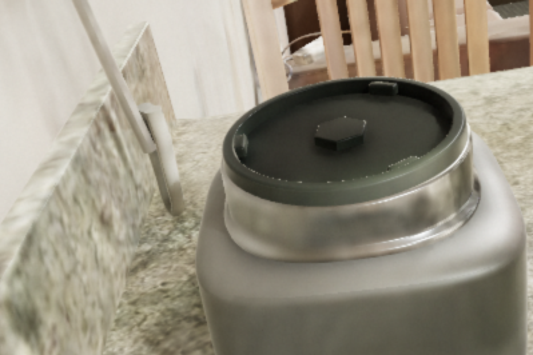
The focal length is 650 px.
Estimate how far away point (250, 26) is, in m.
0.89
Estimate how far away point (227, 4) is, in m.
1.28
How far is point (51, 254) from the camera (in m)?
0.34
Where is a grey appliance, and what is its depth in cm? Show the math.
Position in the image: (397, 227)
Opposite edges: (195, 255), (526, 228)
Size in the image = sqrt((526 - 195)^2 + (255 - 228)^2) = 332 px
Actual size ≈ 15.5 cm
Distance = focal length * actual size / size in the image = 650 * 15.5 / 332 = 30.3 cm
